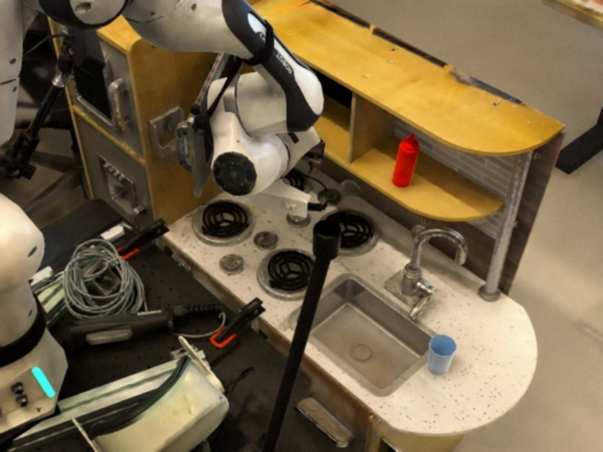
<question>Give the depth of the blue cup at (445, 346) relative to the camera. Report lengths in meters.</question>
<answer>~1.44 meters</answer>
<question>Checking: how far is the faucet at (416, 258) from my camera right now? Report lengths in meters.</question>
<answer>~1.49 meters</answer>
<question>Find the real distance, not the image one, between the faucet at (416, 258) and pixel (342, 363). Report lengths in meters.</question>
<answer>~0.24 meters</answer>
<question>Is pixel (95, 151) farther from the camera than pixel (154, 371), or is it the other way around?</question>
<answer>pixel (95, 151)</answer>
